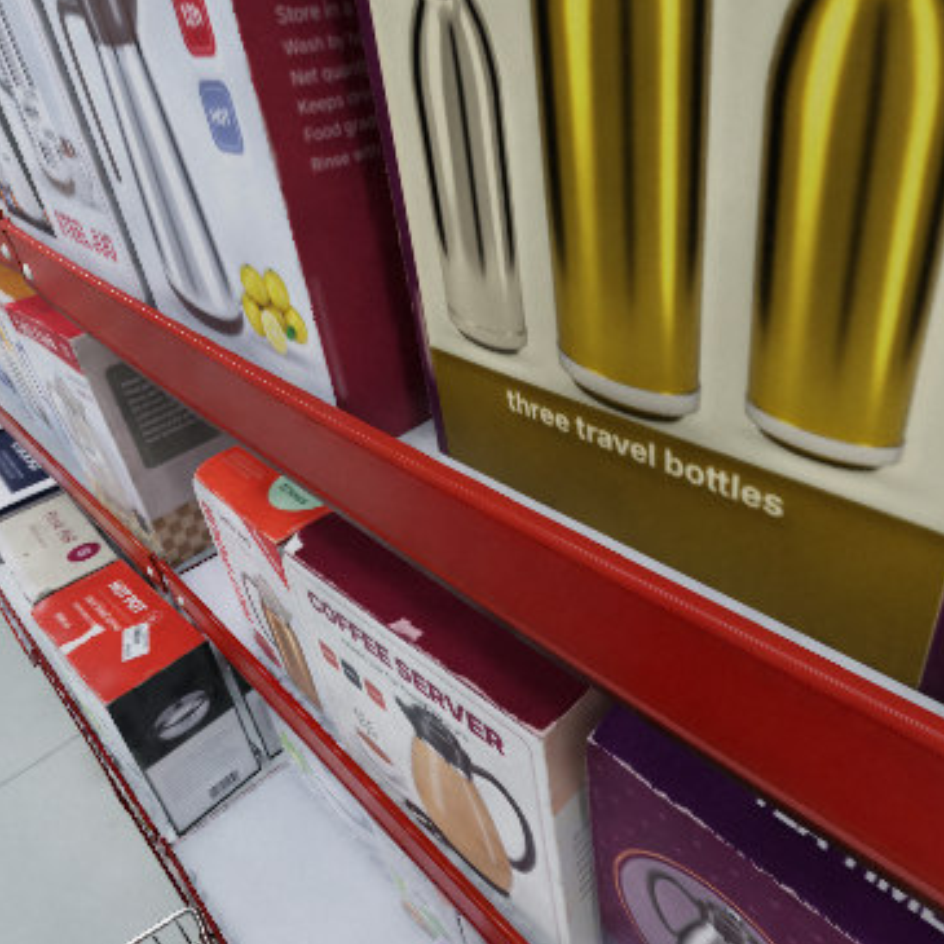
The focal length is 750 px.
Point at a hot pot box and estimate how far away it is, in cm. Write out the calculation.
Pixel: (107, 624)
Endpoints: (88, 574), (221, 804)
Size in the image = sqrt((221 - 88)**2 + (804 - 574)**2) = 266 px
Actual size ~ 30.8 cm
Depth = focal length * actual size / size in the image = 750 * 30.8 / 266 = 86.8 cm
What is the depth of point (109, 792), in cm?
175.5
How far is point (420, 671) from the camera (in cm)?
35.5
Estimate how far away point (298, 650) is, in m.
0.511
